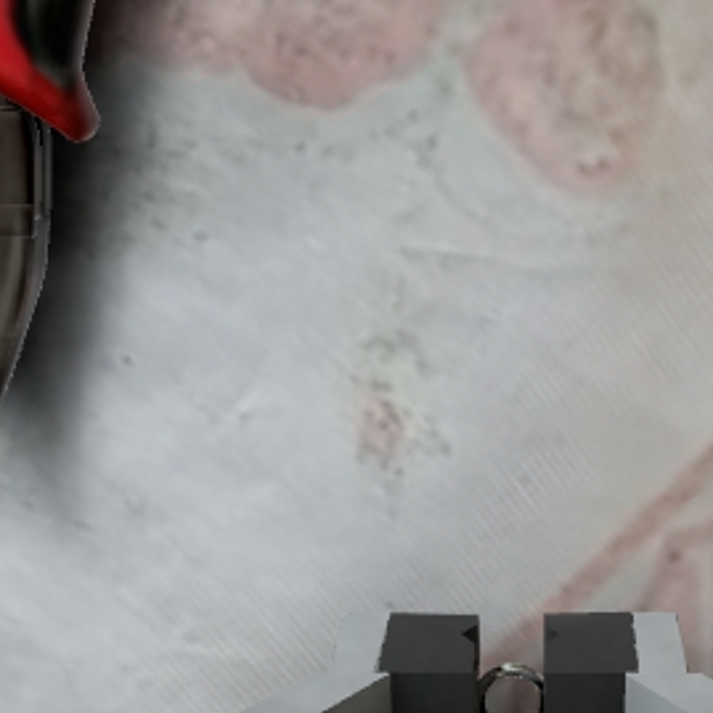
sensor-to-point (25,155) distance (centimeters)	16.8
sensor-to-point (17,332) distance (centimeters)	17.5
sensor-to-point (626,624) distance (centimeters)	16.5
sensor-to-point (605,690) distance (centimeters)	15.5
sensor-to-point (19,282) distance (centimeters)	17.2
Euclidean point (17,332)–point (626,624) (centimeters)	7.2
